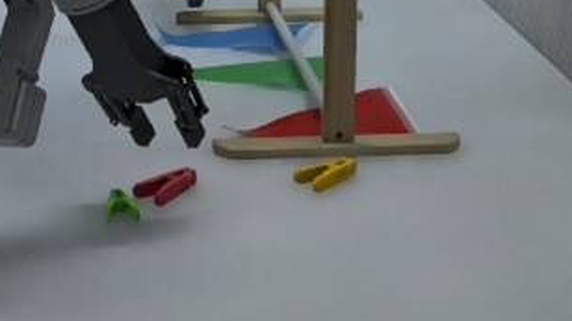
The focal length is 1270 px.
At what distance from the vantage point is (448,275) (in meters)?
0.927

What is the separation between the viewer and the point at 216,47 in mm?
1415

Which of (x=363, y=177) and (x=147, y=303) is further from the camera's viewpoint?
(x=363, y=177)

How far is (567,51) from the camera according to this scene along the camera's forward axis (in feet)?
4.443

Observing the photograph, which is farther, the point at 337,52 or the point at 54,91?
the point at 54,91

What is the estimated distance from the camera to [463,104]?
4.149 ft

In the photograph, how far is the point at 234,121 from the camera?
1.207 meters

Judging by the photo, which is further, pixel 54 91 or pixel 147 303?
pixel 54 91

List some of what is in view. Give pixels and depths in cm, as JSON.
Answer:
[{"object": "yellow clip", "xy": [322, 182], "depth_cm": 105.4}, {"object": "blue triangle flag", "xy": [212, 41], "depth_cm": 143.8}, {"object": "red clip", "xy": [168, 180], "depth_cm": 104.4}]

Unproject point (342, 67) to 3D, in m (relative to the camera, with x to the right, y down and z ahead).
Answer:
(0.050, -0.081, 1.108)

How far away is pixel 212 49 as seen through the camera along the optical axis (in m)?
1.416

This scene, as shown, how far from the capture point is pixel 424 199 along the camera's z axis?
105.0 cm

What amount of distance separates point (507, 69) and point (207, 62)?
327mm

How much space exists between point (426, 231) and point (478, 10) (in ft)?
2.156

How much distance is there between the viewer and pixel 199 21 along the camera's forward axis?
1.499 metres

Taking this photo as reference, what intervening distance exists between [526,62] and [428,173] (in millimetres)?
350

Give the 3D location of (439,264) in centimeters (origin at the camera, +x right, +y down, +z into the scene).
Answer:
(11.3, 7.7, 94.3)

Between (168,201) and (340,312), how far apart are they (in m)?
0.217
